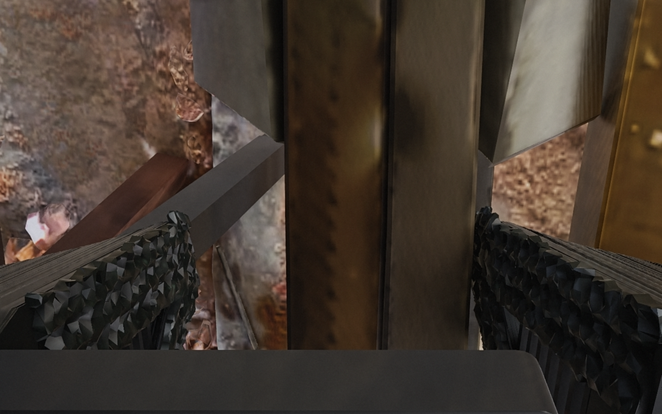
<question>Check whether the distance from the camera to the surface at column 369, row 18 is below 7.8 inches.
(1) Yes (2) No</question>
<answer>1</answer>
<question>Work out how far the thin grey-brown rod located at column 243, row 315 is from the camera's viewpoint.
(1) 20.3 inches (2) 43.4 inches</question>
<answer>2</answer>
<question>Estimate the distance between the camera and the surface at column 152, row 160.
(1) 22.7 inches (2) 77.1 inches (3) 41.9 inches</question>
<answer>3</answer>
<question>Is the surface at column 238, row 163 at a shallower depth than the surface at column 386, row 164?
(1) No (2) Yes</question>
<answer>1</answer>
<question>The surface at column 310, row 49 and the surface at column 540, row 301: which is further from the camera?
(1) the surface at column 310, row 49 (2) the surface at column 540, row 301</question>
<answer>1</answer>
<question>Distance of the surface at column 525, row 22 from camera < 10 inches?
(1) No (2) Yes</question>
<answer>2</answer>
